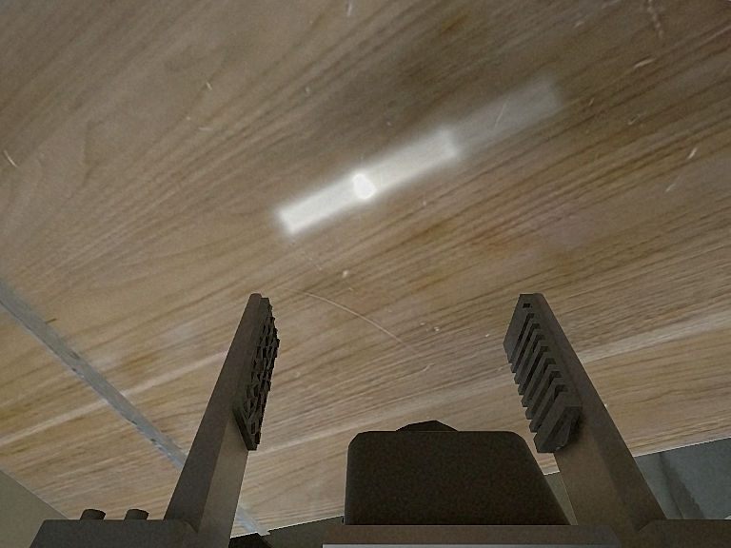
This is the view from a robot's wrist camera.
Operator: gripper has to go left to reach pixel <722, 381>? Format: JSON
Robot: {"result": false}
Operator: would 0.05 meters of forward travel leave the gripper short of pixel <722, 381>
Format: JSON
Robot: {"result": true}
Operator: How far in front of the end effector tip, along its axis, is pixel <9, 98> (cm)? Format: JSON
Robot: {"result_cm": 14.9}
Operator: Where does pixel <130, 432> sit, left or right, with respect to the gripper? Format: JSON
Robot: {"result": "left"}
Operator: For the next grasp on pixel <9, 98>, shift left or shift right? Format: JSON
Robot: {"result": "left"}
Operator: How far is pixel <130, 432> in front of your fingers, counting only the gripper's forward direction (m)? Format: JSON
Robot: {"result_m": 0.096}
